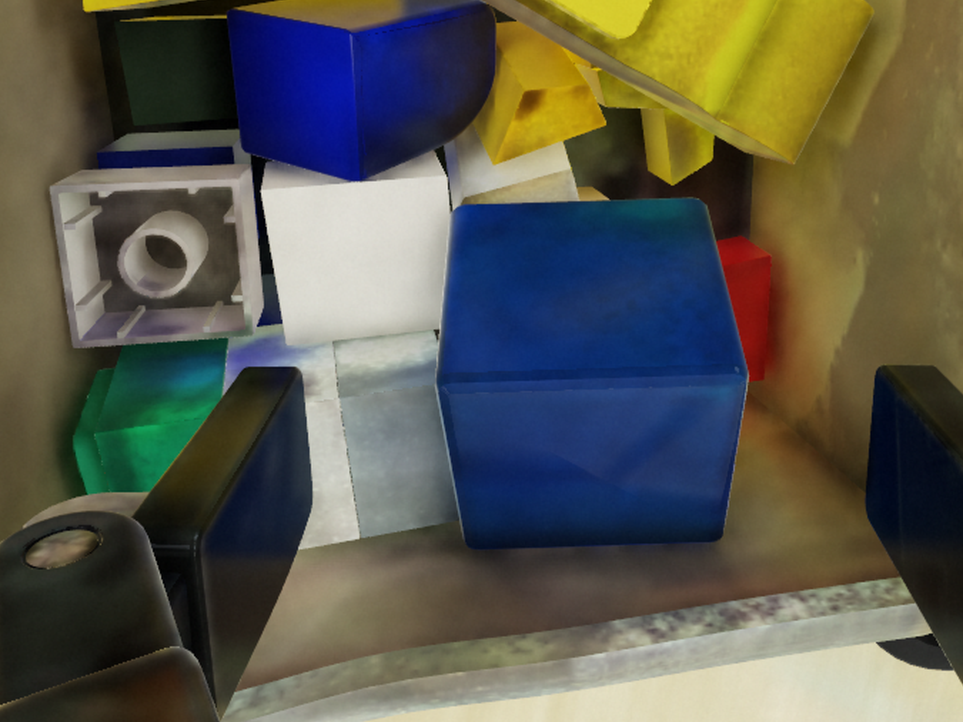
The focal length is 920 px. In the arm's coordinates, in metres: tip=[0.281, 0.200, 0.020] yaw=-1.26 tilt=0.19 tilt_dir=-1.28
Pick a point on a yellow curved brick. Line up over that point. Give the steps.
Yellow curved brick: at (752, 30)
Spot straight below the gripper: (553, 342)
Offset right in the image ≈ 0.042 m
Offset up in the image ≈ 0.047 m
Image right, in the arm's axes = (cos(yaw), sin(yaw)) = (cos(-1.26), sin(-1.26)) = (0.306, -0.952)
Image up, in the arm's axes = (-sin(yaw), cos(yaw)) = (0.952, 0.306)
Move = offset right × image right + offset up × image up = 0.042 × (0.306, -0.952) + 0.047 × (0.952, 0.306) = (0.058, -0.026) m
Target = tip + move = (0.281, 0.200) + (0.058, -0.026) = (0.339, 0.174) m
Length of the move = √(0.058² + (-0.026)²) = 0.064 m
Lined up before moving (within 0.02 m)? 0.064 ≥ 0.02, so no
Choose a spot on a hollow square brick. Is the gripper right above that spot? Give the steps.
Hollow square brick: at (180, 283)
Spot straight below the gripper: (553, 342)
Offset right in the image ≈ -0.062 m
Offset up in the image ≈ 0.002 m
Image right, in the arm's axes = (cos(yaw), sin(yaw)) = (cos(-1.26), sin(-1.26)) = (0.306, -0.952)
Image up, in the arm's axes = (-sin(yaw), cos(yaw)) = (0.952, 0.306)
Move = offset right × image right + offset up × image up = -0.062 × (0.306, -0.952) + 0.002 × (0.952, 0.306) = (-0.017, 0.060) m
Target = tip + move = (0.281, 0.200) + (-0.017, 0.060) = (0.264, 0.260) m
Length of the move = √((-0.017)² + 0.060²) = 0.062 m
Lined up (within 0.02 m)? 0.062 ≥ 0.02, so no
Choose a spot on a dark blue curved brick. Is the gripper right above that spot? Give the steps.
Dark blue curved brick: at (314, 54)
Spot straight below the gripper: (553, 342)
Offset right in the image ≈ -0.036 m
Offset up in the image ≈ 0.043 m
Image right, in the arm's axes = (cos(yaw), sin(yaw)) = (cos(-1.26), sin(-1.26)) = (0.306, -0.952)
Image up, in the arm's axes = (-sin(yaw), cos(yaw)) = (0.952, 0.306)
Move = offset right × image right + offset up × image up = -0.036 × (0.306, -0.952) + 0.043 × (0.952, 0.306) = (0.030, 0.047) m
Target = tip + move = (0.281, 0.200) + (0.030, 0.047) = (0.311, 0.247) m
Length of the move = √(0.030² + 0.047²) = 0.056 m
Lined up (within 0.02 m)? 0.056 ≥ 0.02, so no
